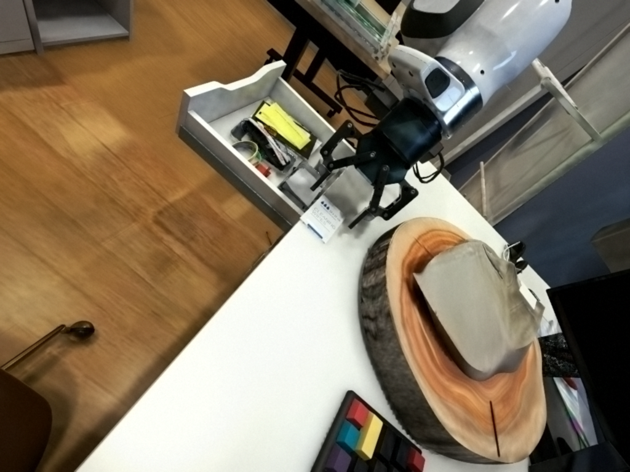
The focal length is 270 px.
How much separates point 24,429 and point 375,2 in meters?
1.71

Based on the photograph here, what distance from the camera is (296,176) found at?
2.029 feet

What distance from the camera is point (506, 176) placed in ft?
3.88

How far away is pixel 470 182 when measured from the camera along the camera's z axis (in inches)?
58.27

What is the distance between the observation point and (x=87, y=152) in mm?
1014

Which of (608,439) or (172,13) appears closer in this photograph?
(608,439)

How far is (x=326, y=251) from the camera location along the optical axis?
0.40 m

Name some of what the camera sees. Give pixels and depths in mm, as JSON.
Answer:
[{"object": "flat yellow paper", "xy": [300, 142], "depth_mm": 693}, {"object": "cleaning wipes packet", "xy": [330, 217], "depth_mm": 436}, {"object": "round wood slice", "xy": [402, 343], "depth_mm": 320}]

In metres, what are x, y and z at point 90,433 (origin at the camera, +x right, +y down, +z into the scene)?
(-0.583, 0.514, 0.707)

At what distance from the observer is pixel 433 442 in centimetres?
31.6

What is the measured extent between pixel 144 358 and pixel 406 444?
0.84 m

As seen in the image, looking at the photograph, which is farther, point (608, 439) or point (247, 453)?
point (608, 439)

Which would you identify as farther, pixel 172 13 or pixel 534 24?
pixel 172 13

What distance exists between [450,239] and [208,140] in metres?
0.48

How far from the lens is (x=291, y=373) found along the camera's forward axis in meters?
0.30

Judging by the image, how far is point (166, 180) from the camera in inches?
44.38

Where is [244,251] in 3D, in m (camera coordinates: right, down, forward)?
(-0.303, 0.068, 1.170)

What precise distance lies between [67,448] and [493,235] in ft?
4.05
